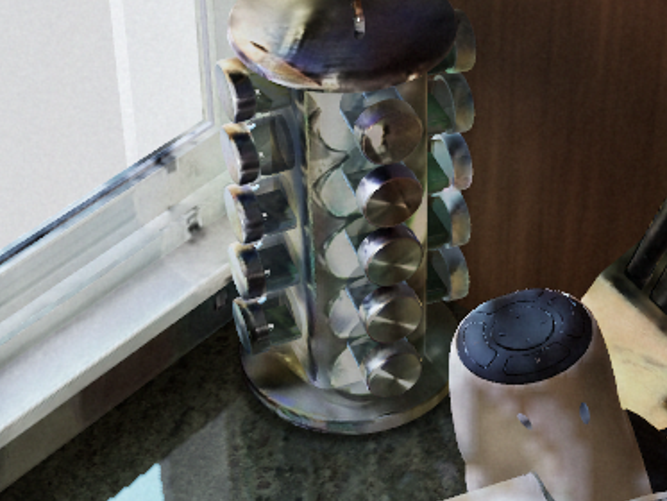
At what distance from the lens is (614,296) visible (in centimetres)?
130.7

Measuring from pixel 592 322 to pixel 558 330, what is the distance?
1.9cm

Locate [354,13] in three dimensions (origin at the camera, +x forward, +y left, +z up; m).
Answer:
(1.314, -0.015, 0.164)

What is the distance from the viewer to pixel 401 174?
4.383 feet

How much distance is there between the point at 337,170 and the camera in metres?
1.373

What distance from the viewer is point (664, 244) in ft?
4.161

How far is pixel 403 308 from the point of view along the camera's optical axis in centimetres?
141.5

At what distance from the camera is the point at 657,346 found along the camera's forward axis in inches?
51.37

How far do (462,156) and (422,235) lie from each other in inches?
2.67

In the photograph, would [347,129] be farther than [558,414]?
Yes

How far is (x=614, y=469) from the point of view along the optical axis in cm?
90.7

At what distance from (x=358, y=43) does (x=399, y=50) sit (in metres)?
0.029

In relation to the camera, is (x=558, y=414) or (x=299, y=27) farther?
(x=299, y=27)

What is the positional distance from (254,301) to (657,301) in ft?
1.118

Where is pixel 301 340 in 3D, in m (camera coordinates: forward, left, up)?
(1.510, 0.025, -0.071)

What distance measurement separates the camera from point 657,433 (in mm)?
947
